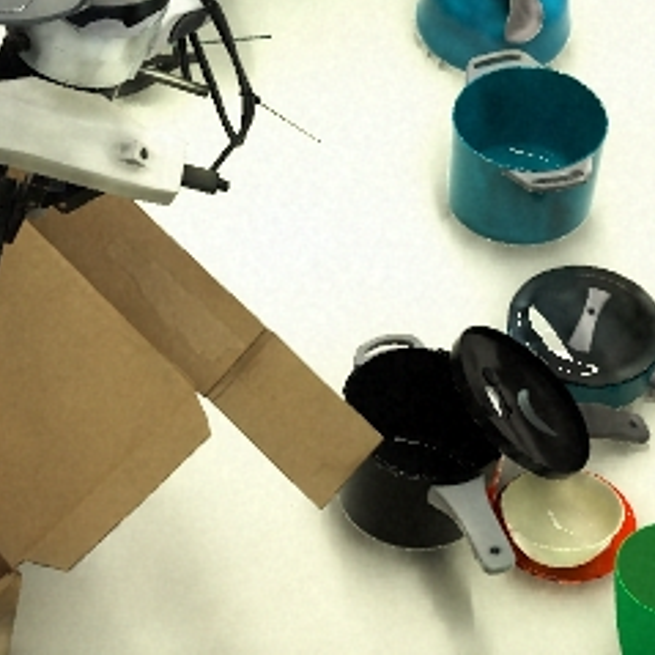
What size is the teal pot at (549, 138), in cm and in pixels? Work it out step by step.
True size ~ 13.7 cm
Edges: (505, 243), (541, 66)
Size in pixels = sqrt((541 - 505)**2 + (243 - 66)**2) = 181 px
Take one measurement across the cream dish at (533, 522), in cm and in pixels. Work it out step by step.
True size ~ 8.1 cm
Edges: (504, 519), (624, 519)
Size in pixels = 624 - 504 = 120 px
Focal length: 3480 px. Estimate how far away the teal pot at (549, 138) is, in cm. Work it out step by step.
Depth = focal length * true size / size in pixels = 3480 * 13.7 / 181 = 263.4 cm
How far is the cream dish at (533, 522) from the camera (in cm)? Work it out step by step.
Depth = focal length * true size / size in pixels = 3480 * 8.1 / 120 = 234.9 cm
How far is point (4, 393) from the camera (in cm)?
222.7
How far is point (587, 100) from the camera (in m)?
2.566
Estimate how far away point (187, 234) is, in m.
2.543
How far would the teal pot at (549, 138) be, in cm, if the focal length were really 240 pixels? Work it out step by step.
Depth = focal length * true size / size in pixels = 240 * 13.7 / 181 = 18.2 cm
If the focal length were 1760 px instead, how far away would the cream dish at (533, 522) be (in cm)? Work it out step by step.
Depth = focal length * true size / size in pixels = 1760 * 8.1 / 120 = 118.8 cm
